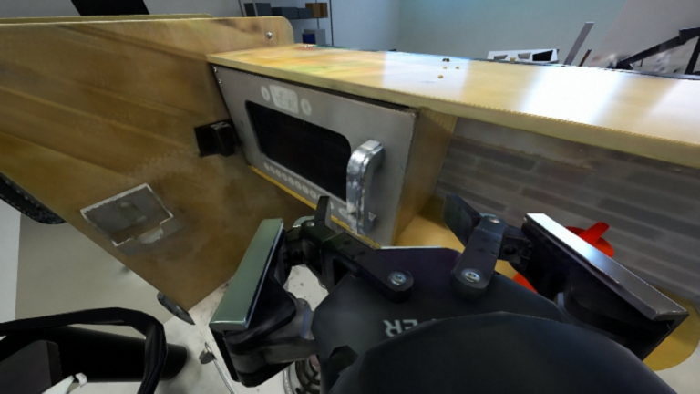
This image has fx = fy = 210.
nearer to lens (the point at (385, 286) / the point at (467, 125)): The point at (385, 286).
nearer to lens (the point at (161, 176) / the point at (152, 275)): The point at (161, 176).
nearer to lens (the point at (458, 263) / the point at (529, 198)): The point at (458, 263).
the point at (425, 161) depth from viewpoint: 0.221 m.
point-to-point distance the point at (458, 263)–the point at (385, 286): 0.030 m.
